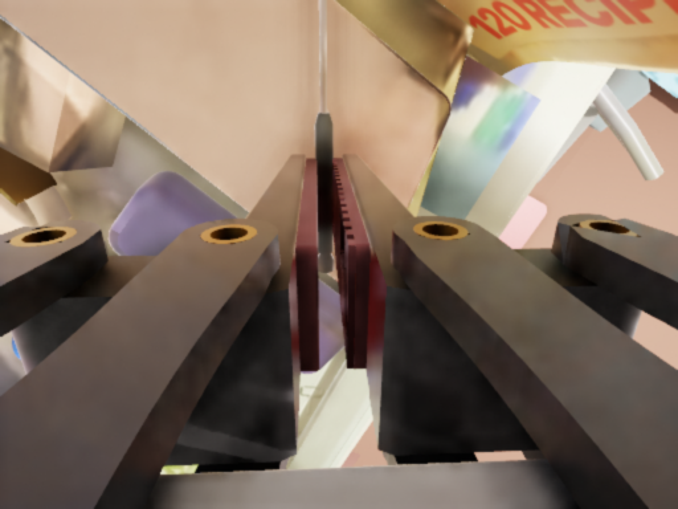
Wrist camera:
Query: Find the distance between the spot at pixel x=408, y=382 and the camera.
Result: ~0.049 metres
Query: If I'm looking through this camera, how far away is the spot at pixel x=530, y=235?
Result: ~1.331 metres
Query: Need to know the nearer one: the spot at pixel x=436, y=176 or the spot at pixel x=579, y=21.
Result: The spot at pixel x=579, y=21
Query: Find the depth of the spot at pixel x=231, y=55.
Result: ~0.116 metres
Query: What depth does the camera see the spot at pixel x=329, y=489 at?
Result: ~0.023 metres
